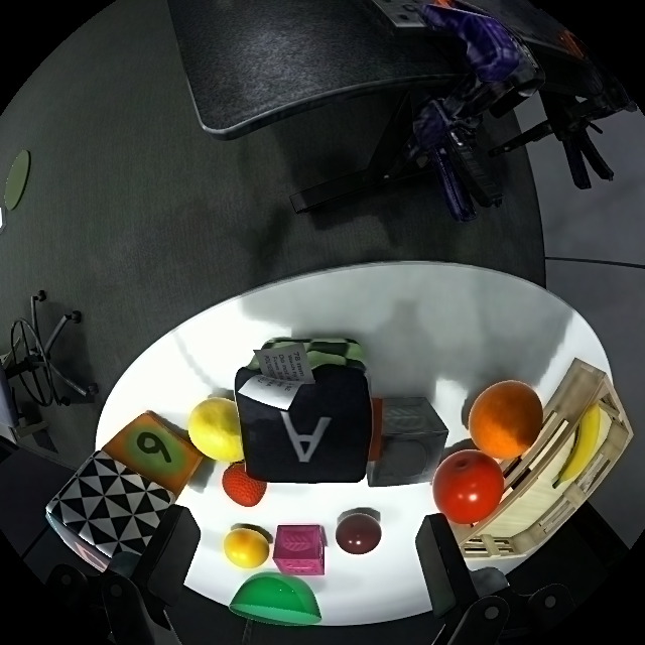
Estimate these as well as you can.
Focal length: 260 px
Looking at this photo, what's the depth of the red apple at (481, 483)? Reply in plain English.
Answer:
Looking through the camera, the red apple at (481, 483) is about 17.0 centimetres away.
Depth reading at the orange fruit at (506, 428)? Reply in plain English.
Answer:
The distance from the camera to the orange fruit at (506, 428) comes out to 15.8 centimetres.
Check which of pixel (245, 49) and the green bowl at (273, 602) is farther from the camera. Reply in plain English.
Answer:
Of pixel (245, 49) and the green bowl at (273, 602), the one with the larger depth is the green bowl at (273, 602).
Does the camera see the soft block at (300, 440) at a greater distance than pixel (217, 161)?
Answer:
No.
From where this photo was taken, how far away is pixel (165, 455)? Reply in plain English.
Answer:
From where the picture was taken, pixel (165, 455) is about 19.5 centimetres away.
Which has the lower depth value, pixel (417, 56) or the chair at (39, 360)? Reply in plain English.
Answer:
In the depth comparison of pixel (417, 56) and the chair at (39, 360), the closer one is pixel (417, 56).
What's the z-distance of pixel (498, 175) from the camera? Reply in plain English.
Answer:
Measured from the camera, pixel (498, 175) is 81.4 centimetres away.
